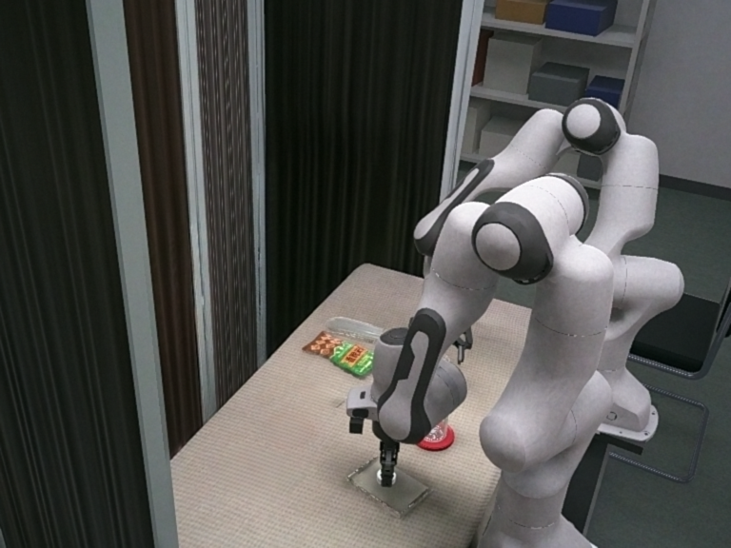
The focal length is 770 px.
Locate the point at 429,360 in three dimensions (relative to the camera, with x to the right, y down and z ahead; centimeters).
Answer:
(10.0, 13.4, 119.5)

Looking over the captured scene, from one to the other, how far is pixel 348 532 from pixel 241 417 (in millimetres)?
393

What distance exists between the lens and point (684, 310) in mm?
2690

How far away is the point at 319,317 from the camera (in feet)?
6.72

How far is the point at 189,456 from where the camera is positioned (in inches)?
62.26

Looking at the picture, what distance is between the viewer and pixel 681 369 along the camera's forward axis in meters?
2.46

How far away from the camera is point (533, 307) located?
1.11 meters

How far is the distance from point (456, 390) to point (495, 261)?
1.178 ft

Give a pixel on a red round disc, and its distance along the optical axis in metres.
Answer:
[449,441], 1.642 metres

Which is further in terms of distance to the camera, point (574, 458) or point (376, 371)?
point (376, 371)

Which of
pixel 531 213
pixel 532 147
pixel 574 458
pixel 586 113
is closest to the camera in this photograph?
pixel 531 213

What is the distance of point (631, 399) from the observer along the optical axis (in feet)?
5.46

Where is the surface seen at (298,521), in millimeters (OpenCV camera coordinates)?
(-127, 469, 1448)

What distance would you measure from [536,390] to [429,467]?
532 millimetres

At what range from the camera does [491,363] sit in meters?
1.91

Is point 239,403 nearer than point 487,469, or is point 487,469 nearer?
point 487,469

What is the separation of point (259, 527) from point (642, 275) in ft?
2.95

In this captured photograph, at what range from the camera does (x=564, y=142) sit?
1.64 m

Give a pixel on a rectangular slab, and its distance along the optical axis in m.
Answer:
(364, 480), 1.543 m
